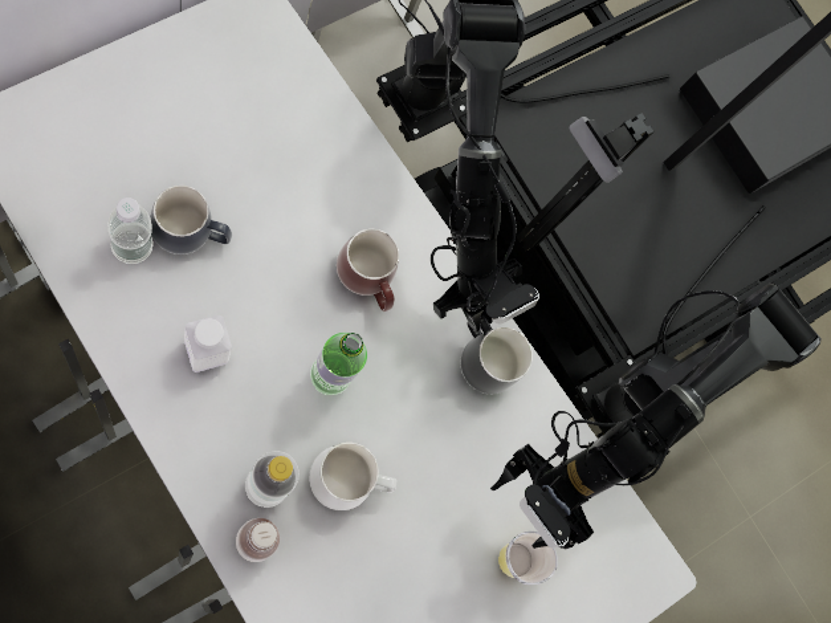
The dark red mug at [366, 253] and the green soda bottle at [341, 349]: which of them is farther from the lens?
The dark red mug.

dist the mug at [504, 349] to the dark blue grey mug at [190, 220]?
0.52 metres.

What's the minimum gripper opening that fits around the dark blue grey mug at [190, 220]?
0.09 metres.

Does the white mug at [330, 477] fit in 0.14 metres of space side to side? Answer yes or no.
Yes.

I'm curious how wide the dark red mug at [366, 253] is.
0.09 metres.

